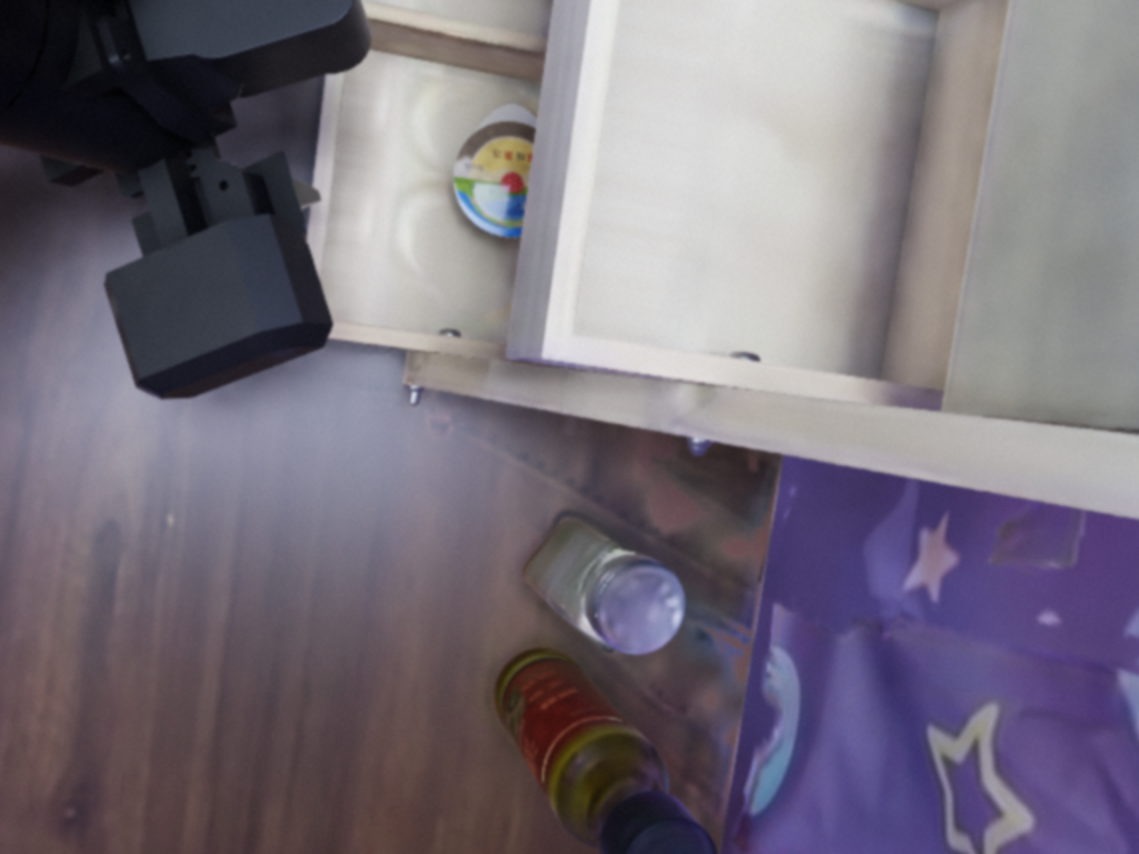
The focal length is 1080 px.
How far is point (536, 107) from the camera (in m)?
0.504
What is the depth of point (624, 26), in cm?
32.5
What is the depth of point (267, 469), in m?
0.497
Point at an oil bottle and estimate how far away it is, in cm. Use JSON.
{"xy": [551, 720], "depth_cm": 44.6}
